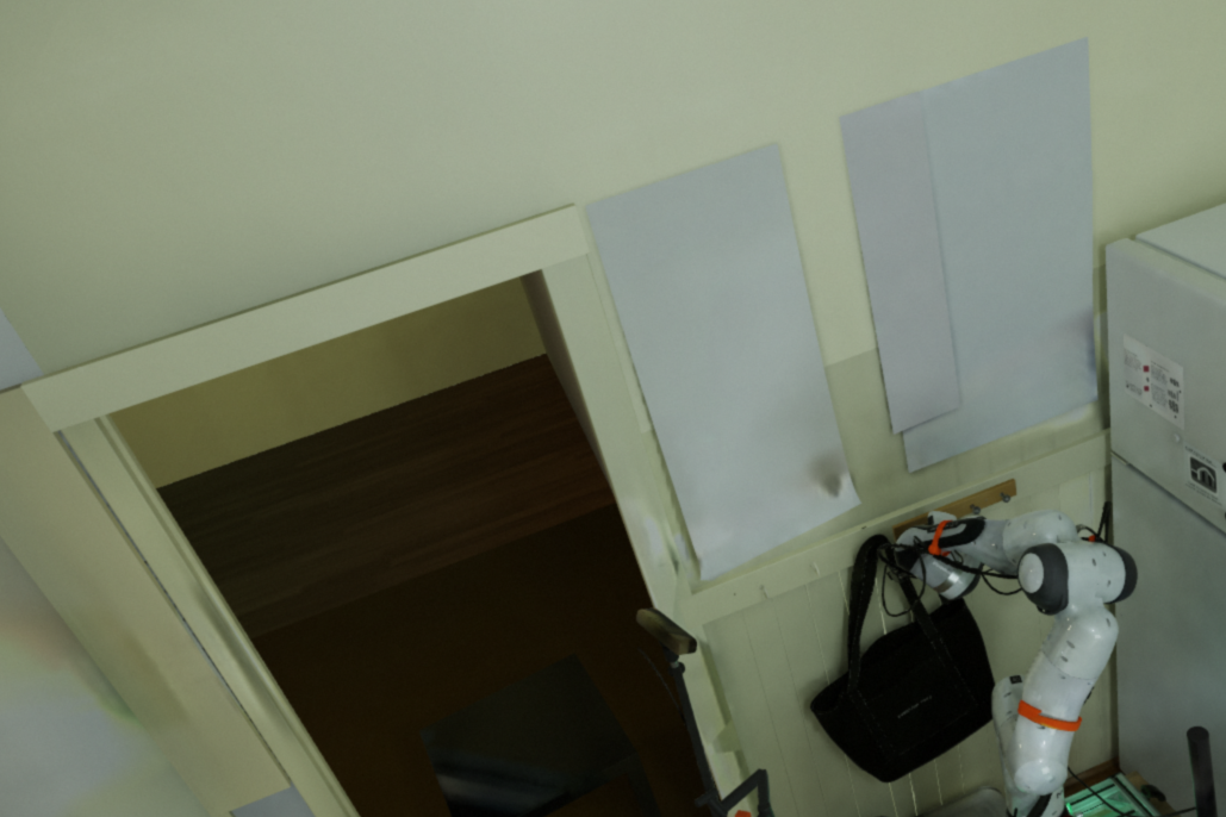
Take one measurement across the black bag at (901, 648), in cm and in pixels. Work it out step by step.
True size: about 45.8 cm
Edge pixels: (811, 709), (967, 605)
Size in the image = sqrt((967 - 811)^2 + (709 - 605)^2) = 187 px
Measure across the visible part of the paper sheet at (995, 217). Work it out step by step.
True size: about 80.9 cm
Edge pixels: (991, 67), (1001, 437)
Size in the image = sqrt((1001 - 991)^2 + (437 - 67)^2) = 370 px
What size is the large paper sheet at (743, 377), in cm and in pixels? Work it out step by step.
True size: about 80.2 cm
Edge pixels: (680, 175), (793, 538)
Size in the image = sqrt((793 - 680)^2 + (538 - 175)^2) = 380 px
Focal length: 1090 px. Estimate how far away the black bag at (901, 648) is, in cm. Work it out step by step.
Distance = focal length * true size / size in the image = 1090 * 45.8 / 187 = 267.0 cm
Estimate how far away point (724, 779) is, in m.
2.756
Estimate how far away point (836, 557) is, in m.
2.524
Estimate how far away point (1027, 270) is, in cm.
232.9
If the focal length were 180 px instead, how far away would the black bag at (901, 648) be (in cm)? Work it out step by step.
Distance = focal length * true size / size in the image = 180 * 45.8 / 187 = 44.1 cm
